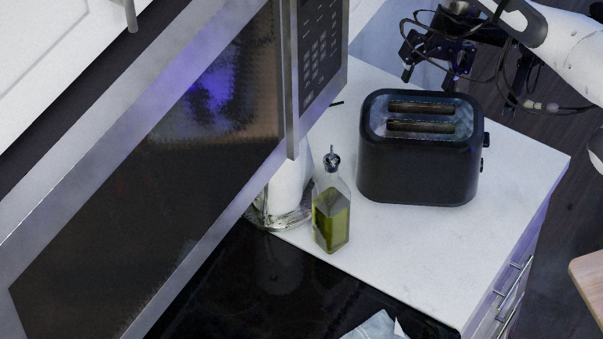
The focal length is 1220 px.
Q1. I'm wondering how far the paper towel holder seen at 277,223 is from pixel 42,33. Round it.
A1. 1.2 m

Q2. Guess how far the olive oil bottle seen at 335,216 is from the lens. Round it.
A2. 2.3 m

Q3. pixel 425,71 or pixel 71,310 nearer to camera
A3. Pixel 71,310

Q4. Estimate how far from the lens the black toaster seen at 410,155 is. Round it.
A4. 2.3 m

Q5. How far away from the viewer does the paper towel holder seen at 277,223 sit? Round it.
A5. 2.4 m

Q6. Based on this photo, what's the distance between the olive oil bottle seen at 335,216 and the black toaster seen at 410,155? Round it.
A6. 0.2 m

